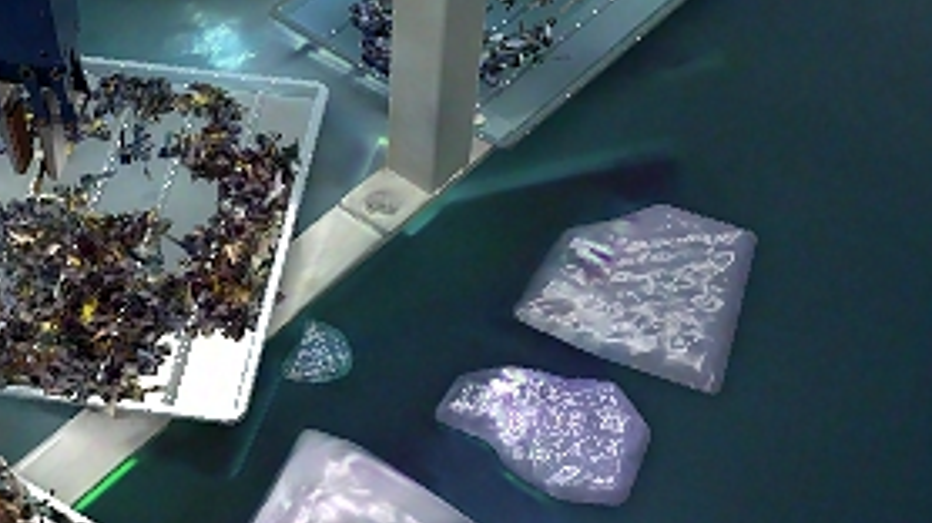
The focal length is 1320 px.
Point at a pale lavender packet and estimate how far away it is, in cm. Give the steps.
Position in the image: (682, 326)
Edge pixels: (546, 251), (737, 315)
Size in the image = √((737 - 546)² + (315 - 251)²) = 201 px
Real size ≈ 13.2 cm
Depth = focal length × real size / size in the image = 1320 × 13.2 / 201 = 86.7 cm
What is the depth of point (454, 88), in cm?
86.3
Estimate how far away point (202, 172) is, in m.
0.94
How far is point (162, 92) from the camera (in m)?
0.97
